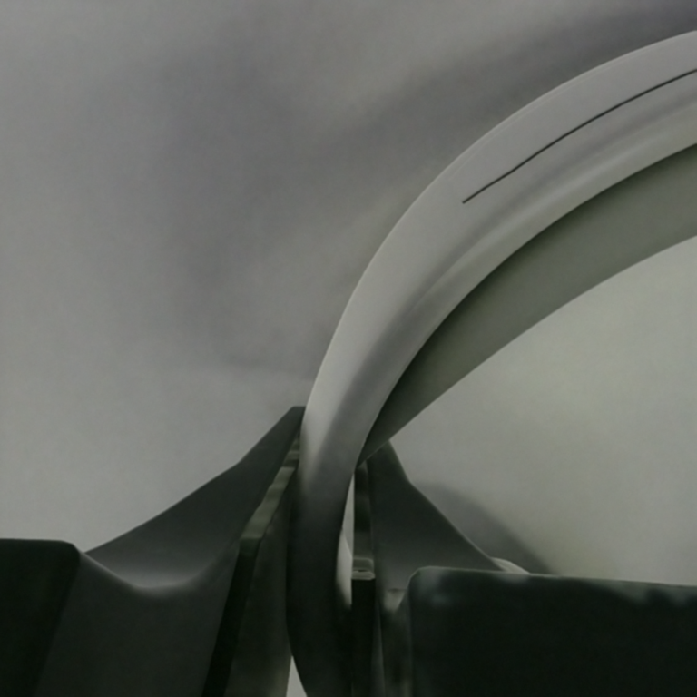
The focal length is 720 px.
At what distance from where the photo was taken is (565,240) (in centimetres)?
9.3

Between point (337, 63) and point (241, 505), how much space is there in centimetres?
8.3

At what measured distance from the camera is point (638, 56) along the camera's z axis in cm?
10.5

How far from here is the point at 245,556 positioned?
8.1 cm

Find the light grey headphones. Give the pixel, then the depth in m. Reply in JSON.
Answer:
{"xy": [427, 305], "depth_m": 0.091}

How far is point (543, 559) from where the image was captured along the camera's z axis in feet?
0.66

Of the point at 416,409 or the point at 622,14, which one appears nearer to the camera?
the point at 416,409

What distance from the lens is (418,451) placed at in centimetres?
17.9

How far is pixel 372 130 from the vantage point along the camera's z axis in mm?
138

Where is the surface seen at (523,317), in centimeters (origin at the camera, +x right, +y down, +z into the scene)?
(2.3, -0.4, 9.7)

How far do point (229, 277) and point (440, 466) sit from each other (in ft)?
0.24

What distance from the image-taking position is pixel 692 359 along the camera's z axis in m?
0.17

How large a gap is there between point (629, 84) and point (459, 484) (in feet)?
0.38

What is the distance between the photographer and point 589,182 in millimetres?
85

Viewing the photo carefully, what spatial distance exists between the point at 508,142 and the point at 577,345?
7.5 centimetres

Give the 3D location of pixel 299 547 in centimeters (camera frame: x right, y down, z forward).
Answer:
(-0.7, 2.9, 10.6)

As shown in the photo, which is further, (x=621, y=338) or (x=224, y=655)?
(x=621, y=338)

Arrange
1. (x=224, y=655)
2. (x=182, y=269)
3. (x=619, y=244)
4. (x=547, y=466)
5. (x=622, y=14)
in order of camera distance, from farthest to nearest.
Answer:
1. (x=547, y=466)
2. (x=182, y=269)
3. (x=622, y=14)
4. (x=619, y=244)
5. (x=224, y=655)
